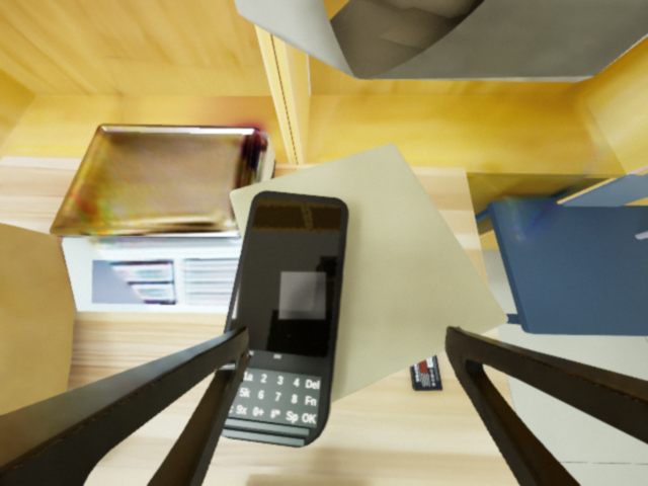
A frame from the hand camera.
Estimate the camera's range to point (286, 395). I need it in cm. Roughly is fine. 11
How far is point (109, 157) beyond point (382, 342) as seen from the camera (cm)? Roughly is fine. 21
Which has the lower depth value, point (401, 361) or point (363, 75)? point (363, 75)
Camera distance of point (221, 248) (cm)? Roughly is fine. 32
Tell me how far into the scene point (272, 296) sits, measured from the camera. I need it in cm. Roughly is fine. 12
